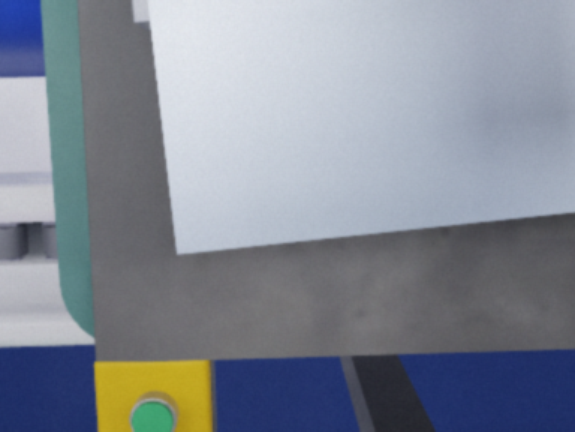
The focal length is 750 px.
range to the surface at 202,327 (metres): 0.346
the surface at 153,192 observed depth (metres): 0.336
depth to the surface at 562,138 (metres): 0.175
